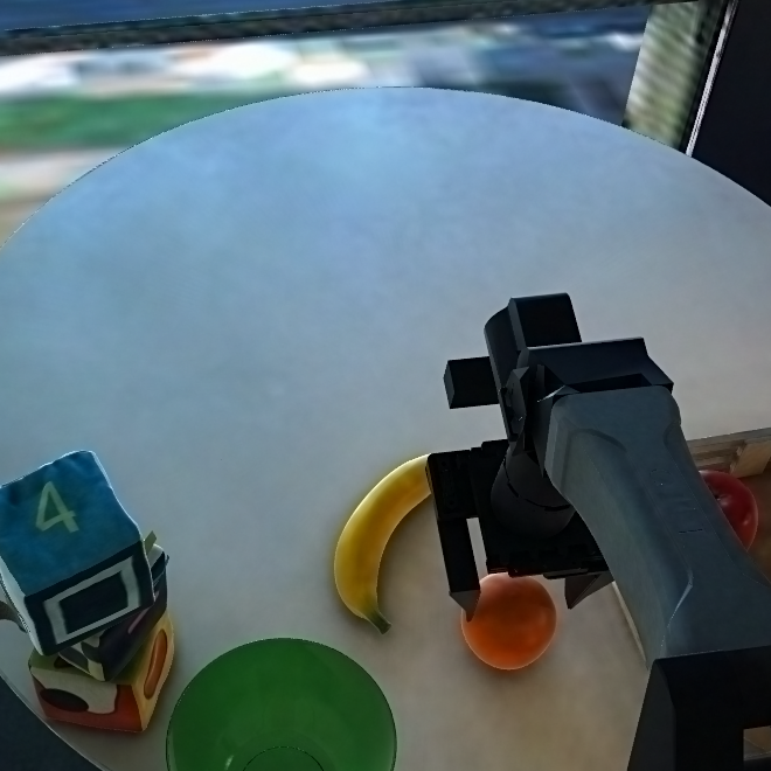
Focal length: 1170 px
How wide do my fingers need to spread to hold the plush toy cube at (47, 572) (mm)? Digits only.
84
I want to know how far the plush toy cube at (47, 572) is from the yellow banana at (411, 478). I need it in mm. Digits only.
377
Please identify which of the yellow banana at (411, 478) and the plush toy cube at (47, 572) is nearest the camera.
plush toy cube
camera to the green bowl at (304, 750) distance pls
I need it in mm. Digits only.
855
